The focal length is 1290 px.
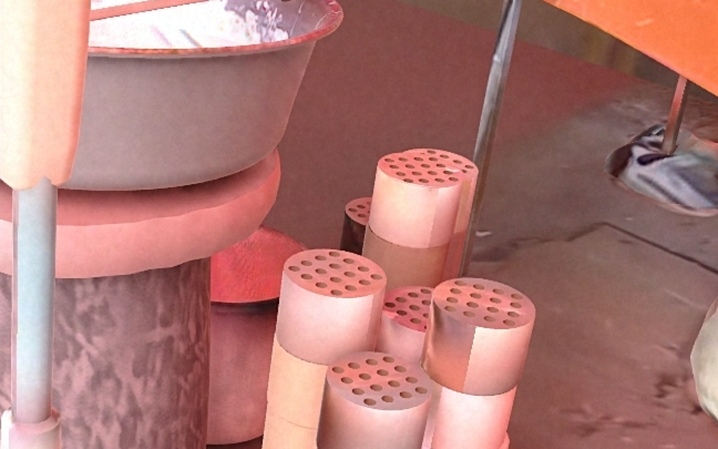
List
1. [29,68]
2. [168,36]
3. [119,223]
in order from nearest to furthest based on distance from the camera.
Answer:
[29,68]
[119,223]
[168,36]

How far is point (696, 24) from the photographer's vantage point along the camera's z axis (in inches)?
76.64

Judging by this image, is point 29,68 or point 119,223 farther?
point 119,223

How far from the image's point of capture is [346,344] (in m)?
1.218

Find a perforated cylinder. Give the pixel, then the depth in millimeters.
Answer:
[385, 414], 1142 millimeters

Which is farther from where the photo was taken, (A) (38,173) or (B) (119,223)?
(B) (119,223)

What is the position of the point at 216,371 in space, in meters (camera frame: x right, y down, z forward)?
(-0.196, 0.203, 1.769)

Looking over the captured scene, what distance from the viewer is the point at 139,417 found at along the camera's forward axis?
1.474 meters

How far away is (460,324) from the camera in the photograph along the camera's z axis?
119.0 cm

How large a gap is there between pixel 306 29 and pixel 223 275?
2.014 ft

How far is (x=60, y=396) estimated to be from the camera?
1.415 metres

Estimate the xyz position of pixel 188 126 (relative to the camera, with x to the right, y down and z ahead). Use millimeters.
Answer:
(-164, -94, 1243)

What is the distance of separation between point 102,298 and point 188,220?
152 millimetres

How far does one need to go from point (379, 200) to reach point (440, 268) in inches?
4.37

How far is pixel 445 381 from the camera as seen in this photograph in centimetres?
121.8

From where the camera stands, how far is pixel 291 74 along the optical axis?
1.329 m

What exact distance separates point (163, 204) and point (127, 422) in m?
0.294

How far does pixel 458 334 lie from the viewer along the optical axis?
47.02 inches
